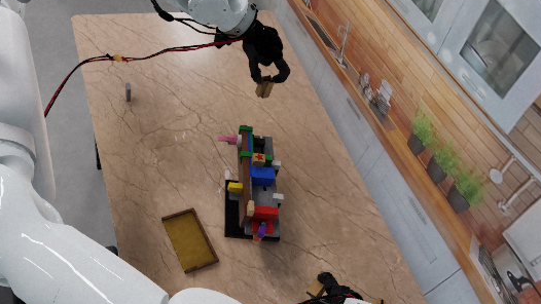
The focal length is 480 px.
> How far away from the viewer does the yellow tray at pixel column 186, row 232 sit?
~1.11 m
> Work out which of the rail at pixel column 243, row 200 and the point at column 169, row 60 is closer to the camera.
The rail at pixel column 243, row 200
> what depth is the point at column 207, row 48 at
~1.54 m
> Now determine: the point at column 76, row 227 or the point at column 96, row 115, which is farther from the camera?
The point at column 76, row 227
> How far off is the point at column 153, row 60 from whoever took this picture?
~1.45 m
> Which one is more in the foreground, the point at column 64, row 177 or the point at column 328, row 156?
The point at column 328, row 156
